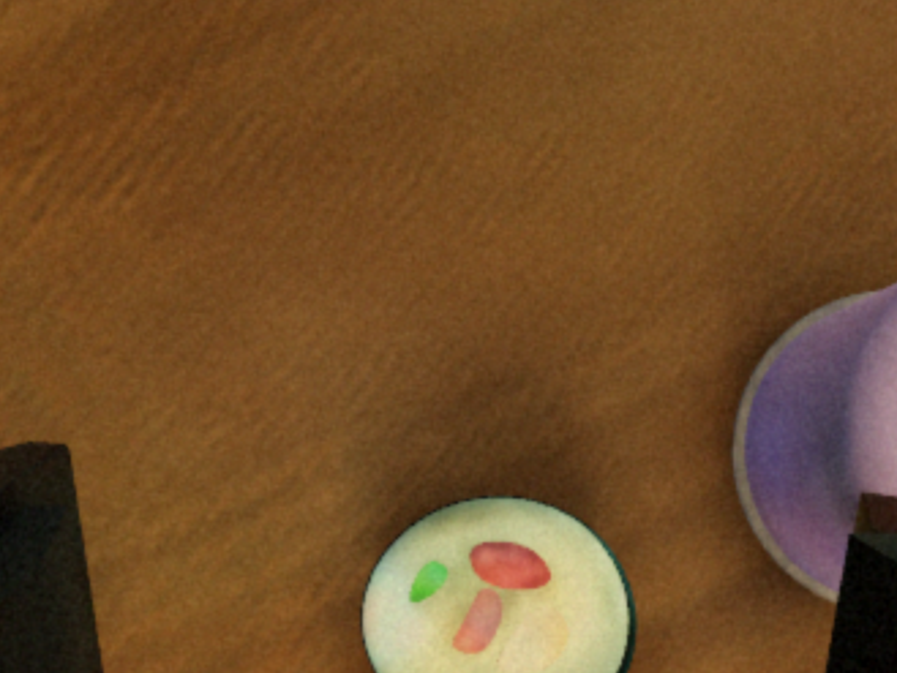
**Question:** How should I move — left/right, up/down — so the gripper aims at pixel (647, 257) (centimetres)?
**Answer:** 3.2 cm to the right, then 0.3 cm up

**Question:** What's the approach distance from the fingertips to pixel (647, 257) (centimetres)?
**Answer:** 10.0 cm

